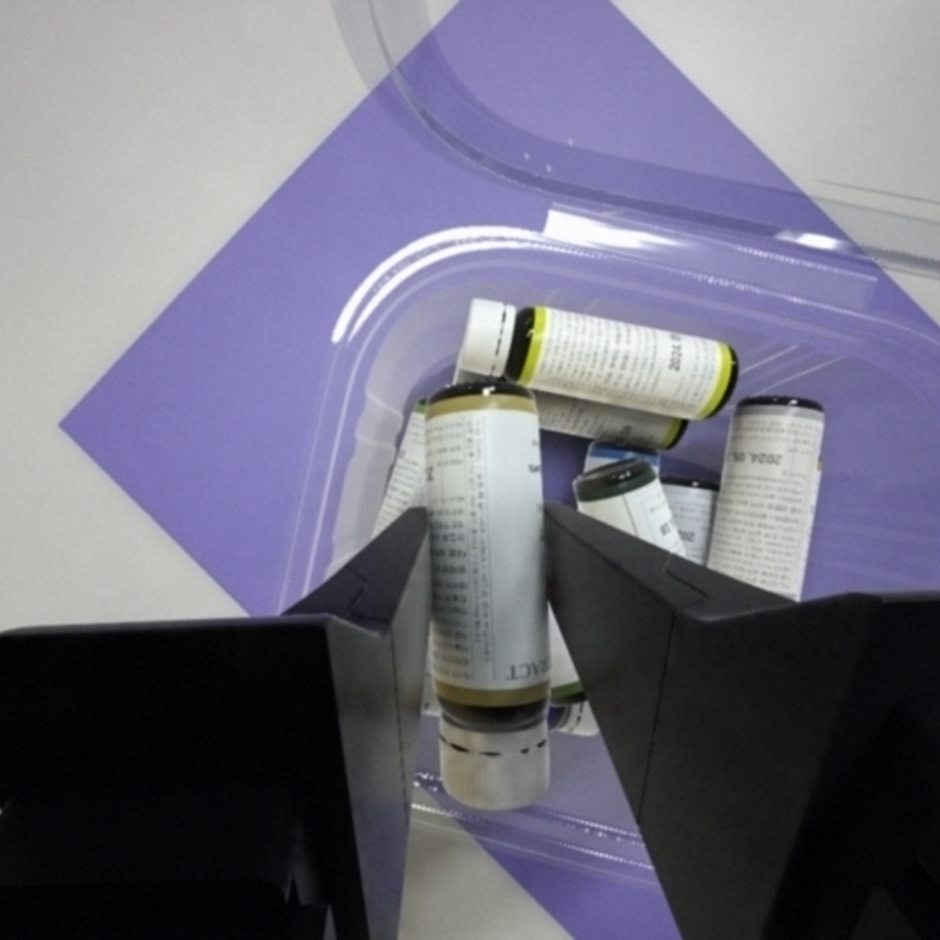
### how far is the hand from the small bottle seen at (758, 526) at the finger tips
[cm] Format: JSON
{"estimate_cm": 9}

